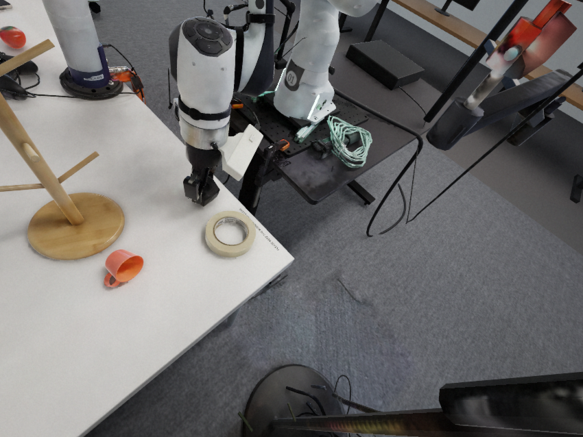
Query: Depth difference? the flat black box @ (391, 61) vs. the orange-red cup @ (128, 262). Answer in m. Round it. Number only.
Result: 0.79
Query: When you look at this photo, can you tell me which of the two, the spot at pixel (238, 396) or the spot at pixel (93, 194), is positioned farther away from the camera that took it?
Result: spot at pixel (238, 396)
Query: Find the depth of the red tomato @ (14, 35). Answer in m. Round it. Number only.
Result: 0.76
Query: How much deeper does the spot at pixel (415, 405) sit in the image than the spot at pixel (233, 309)? Answer in m. Round it. Number only.
Result: 0.68
Query: I want to know how far the spot at pixel (60, 259) is from the camera. Answer in m. Round it. Number only.
Result: 0.48
Query: I need to know which is nearer the camera, the spot at pixel (407, 302) or the spot at pixel (114, 394).
Result: spot at pixel (114, 394)
Query: Not the pixel distance, the real one: how far is the orange-red cup @ (128, 262) from the red tomato @ (14, 35)? Answer in m. Round it. Number only.
Result: 0.84
Query: What is the true 3D distance from the spot at pixel (407, 302) to the flat black box @ (391, 61)? Answer in m. Round it. Number only.
Result: 1.29
